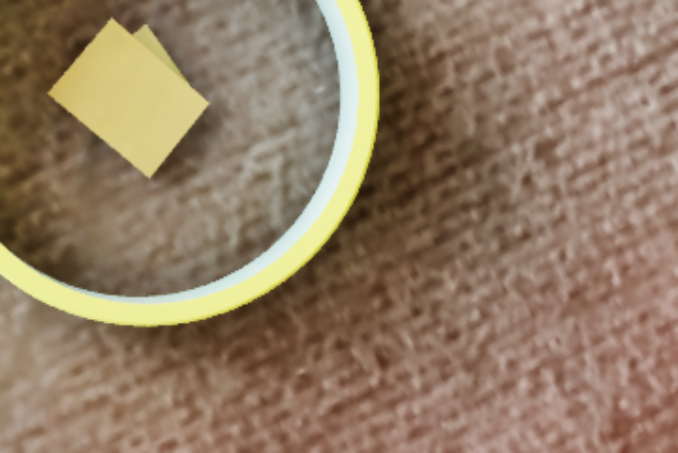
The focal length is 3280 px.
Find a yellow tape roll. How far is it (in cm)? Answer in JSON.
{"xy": [344, 177], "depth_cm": 60.8}
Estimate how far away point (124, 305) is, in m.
0.60
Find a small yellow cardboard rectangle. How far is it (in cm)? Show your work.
Pixel: (119, 113)
Endpoints: (80, 56), (180, 139)
Size in pixels = sqrt((180 - 80)^2 + (139 - 56)^2) = 130 px
Physical size ≈ 2.4 cm
Distance from the camera = focal length * physical size / size in pixels = 3280 * 2.4 / 130 = 60.6 cm
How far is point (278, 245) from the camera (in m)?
0.62
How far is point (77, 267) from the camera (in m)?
0.62
